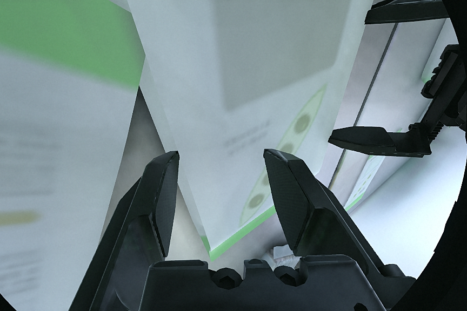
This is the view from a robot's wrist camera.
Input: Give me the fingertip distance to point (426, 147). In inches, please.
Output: About 6 inches.
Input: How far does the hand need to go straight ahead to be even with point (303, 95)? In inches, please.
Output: About 1 inch.
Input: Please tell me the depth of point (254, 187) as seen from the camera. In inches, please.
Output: About 5 inches.
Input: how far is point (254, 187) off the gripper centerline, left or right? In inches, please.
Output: Right: 1 inch.
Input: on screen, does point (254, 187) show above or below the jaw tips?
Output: In the photo, point (254, 187) is below the jaw tips.
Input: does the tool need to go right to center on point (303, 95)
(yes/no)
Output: Yes.
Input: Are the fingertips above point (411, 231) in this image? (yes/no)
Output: Yes.
